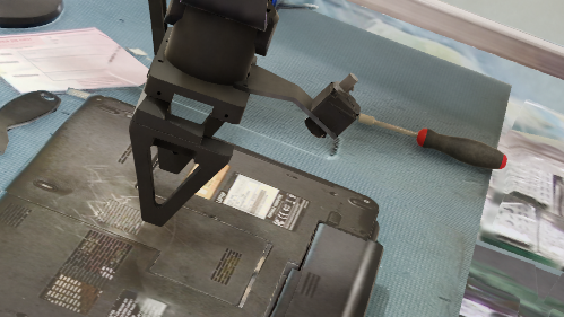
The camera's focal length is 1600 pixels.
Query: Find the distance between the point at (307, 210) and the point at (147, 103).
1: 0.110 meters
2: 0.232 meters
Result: 2
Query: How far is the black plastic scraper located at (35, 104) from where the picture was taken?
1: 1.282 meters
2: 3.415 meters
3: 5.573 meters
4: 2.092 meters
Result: 1
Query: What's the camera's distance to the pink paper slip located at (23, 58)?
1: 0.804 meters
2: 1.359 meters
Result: 2
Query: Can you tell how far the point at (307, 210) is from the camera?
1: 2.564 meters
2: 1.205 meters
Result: 2
